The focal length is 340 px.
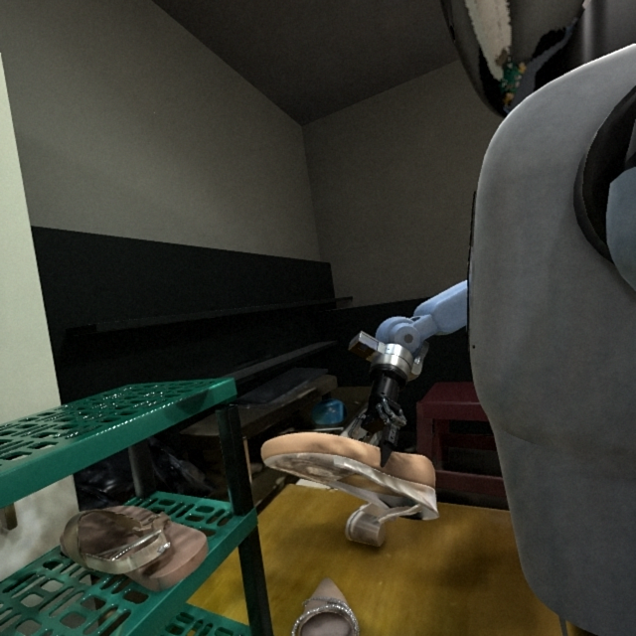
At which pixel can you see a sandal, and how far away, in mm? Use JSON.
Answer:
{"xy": [147, 556], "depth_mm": 362}

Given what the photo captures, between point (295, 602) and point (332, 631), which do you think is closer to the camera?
point (332, 631)

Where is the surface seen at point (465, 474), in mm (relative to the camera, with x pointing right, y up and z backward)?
(601, -638, -1383)

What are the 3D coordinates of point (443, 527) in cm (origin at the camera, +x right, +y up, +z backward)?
(28.8, -48.0, -77.9)

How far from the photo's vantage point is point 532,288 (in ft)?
0.677

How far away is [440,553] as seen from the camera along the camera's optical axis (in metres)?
0.704

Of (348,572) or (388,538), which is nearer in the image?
(348,572)

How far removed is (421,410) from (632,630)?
130.5 cm

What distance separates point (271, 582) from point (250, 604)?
23.7 cm

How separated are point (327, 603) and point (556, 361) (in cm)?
60.6

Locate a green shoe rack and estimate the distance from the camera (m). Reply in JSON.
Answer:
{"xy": [168, 604], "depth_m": 0.359}

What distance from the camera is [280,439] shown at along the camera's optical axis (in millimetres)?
449

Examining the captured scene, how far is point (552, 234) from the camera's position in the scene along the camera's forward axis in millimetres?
191

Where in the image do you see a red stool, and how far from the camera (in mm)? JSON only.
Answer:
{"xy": [440, 395], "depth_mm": 1542}

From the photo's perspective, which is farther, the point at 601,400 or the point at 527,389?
the point at 527,389

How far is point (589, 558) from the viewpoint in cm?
22.5

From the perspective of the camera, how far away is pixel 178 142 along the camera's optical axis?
5.476ft

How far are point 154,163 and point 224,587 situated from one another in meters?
1.598

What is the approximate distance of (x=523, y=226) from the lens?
0.205 m

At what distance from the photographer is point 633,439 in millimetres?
190
